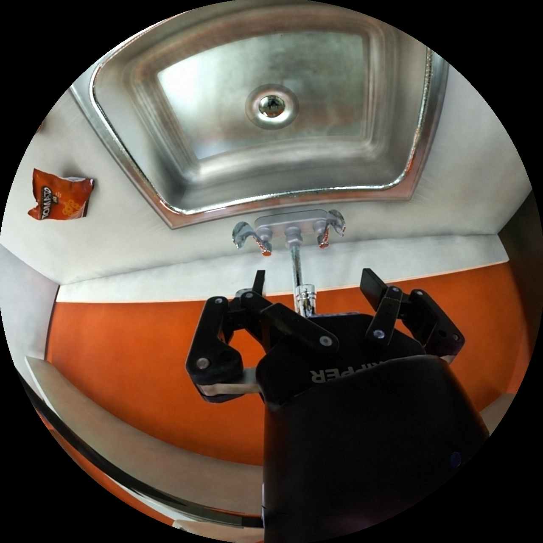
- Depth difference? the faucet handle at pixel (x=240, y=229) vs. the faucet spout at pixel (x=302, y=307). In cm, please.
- The gap is 5.9 cm.
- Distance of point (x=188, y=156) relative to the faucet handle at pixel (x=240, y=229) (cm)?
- Somewhere around 22.7 cm.
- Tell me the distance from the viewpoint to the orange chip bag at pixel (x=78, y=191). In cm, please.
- Approximately 18.0 cm.
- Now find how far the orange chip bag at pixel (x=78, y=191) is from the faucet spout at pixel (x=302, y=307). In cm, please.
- They're about 40.0 cm apart.
